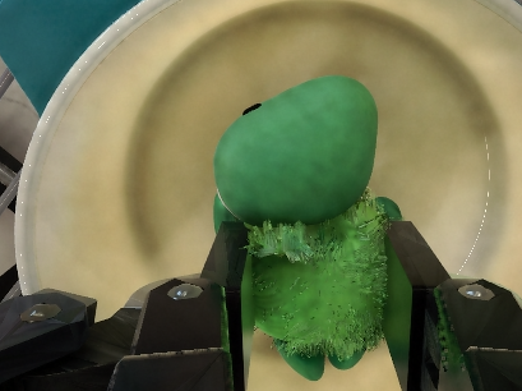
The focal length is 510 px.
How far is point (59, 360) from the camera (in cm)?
6.8
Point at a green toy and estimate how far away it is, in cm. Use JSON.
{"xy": [324, 157], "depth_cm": 9.5}
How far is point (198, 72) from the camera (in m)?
0.15
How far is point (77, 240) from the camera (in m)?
0.13
